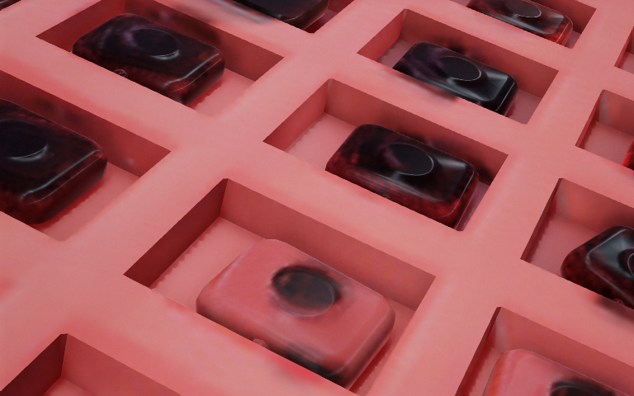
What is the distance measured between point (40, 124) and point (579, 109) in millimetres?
177

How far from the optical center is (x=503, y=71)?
0.364 meters

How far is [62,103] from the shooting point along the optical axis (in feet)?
0.894

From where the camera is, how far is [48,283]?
8.46 inches

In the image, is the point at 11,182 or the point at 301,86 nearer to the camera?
the point at 11,182

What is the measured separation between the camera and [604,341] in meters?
0.241

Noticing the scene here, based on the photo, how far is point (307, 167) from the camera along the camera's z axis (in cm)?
27.2

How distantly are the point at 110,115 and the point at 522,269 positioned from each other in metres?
0.117

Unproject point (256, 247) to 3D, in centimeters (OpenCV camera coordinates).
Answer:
(-1.5, 1.2, 24.5)

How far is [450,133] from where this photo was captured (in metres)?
0.306

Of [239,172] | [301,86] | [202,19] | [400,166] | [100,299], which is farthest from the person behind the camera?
[202,19]

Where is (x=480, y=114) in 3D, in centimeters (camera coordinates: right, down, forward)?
(5.2, -2.7, 31.7)

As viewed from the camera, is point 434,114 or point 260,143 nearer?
point 260,143

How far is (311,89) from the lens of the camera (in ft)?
1.005

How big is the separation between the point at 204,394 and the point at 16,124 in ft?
0.332

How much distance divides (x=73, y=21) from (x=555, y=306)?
0.170 meters

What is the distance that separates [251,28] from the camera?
32.9 cm

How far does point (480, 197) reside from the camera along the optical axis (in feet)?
0.990

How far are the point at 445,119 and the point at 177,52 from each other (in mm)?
86

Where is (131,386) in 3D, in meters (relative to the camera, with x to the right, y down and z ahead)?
(-0.038, 0.038, 0.203)

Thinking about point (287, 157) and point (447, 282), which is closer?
point (447, 282)

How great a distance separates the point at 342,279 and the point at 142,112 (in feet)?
0.253

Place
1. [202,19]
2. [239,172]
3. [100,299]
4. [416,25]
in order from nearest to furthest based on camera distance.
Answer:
[100,299]
[239,172]
[202,19]
[416,25]
